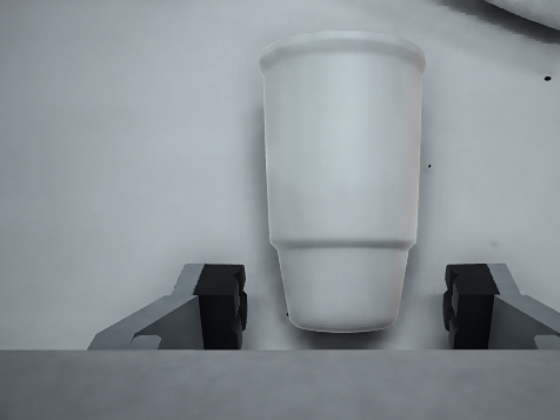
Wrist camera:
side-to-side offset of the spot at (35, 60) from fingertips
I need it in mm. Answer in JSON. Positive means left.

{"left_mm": 97}

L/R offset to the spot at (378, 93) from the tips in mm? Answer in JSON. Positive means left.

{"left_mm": -8}

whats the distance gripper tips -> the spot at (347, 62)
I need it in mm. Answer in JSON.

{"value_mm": 56}

